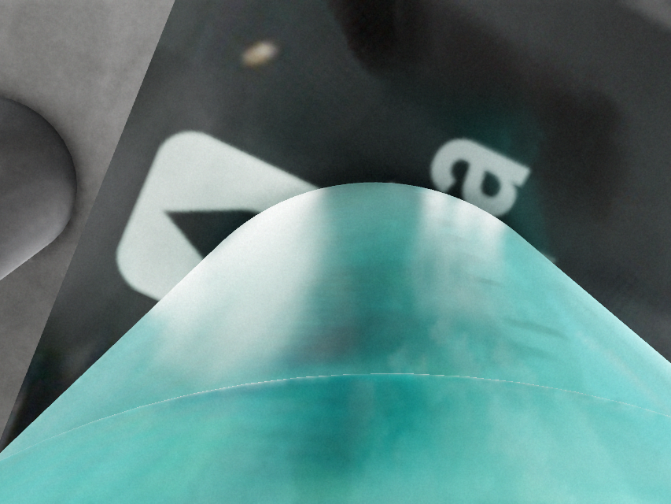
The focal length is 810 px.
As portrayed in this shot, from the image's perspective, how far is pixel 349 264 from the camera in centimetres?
12.2

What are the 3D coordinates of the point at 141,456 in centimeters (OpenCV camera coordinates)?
(-1.5, 1.5, 6.1)

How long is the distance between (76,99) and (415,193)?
18.84 inches

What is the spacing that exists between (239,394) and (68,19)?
1.947 ft

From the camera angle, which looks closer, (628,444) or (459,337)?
(628,444)

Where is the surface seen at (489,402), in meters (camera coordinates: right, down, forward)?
(0.012, 0.012, 0.065)

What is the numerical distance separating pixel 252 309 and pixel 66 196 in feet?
1.79

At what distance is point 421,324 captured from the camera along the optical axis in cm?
9.1

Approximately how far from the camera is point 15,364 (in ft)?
2.24

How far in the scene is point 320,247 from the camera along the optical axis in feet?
0.45

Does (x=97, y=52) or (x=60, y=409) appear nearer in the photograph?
(x=60, y=409)

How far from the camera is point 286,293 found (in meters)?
0.11

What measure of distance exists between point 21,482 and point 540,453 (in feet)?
0.13

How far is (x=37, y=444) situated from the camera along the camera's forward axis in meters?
0.07

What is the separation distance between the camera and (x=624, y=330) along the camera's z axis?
0.407 feet

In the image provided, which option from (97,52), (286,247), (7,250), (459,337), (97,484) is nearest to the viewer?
(97,484)

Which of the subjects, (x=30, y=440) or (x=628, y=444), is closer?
(x=628, y=444)

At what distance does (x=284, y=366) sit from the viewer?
80 millimetres

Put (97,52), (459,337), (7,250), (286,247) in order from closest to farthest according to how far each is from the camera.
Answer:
1. (459,337)
2. (286,247)
3. (7,250)
4. (97,52)

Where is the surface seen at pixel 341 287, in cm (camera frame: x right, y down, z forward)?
(0.1, 0.5, 10.9)

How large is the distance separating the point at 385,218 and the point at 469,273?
43 mm

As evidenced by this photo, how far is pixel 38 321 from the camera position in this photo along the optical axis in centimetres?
67.0
